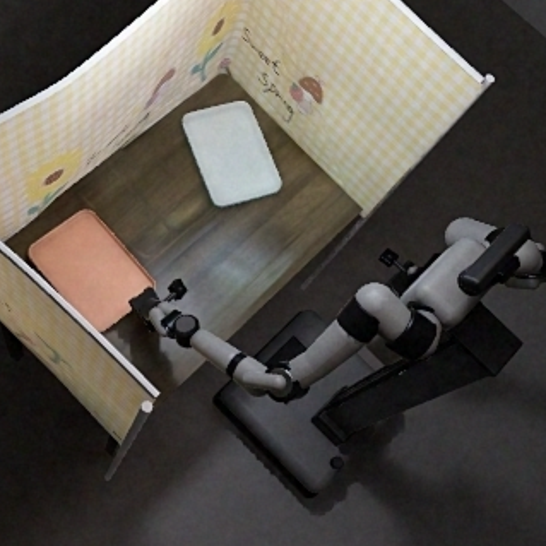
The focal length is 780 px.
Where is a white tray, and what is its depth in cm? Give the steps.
Location: (230, 177)
Opposite edges: (213, 106), (249, 198)
Size in pixels = sqrt((249 - 213)^2 + (198 - 106)^2) = 99 px
Real size ≈ 30.1 cm
Distance = focal length * real size / size in pixels = 780 * 30.1 / 99 = 237.2 cm
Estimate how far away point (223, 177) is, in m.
2.23
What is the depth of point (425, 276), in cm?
161.2
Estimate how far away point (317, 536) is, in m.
2.72
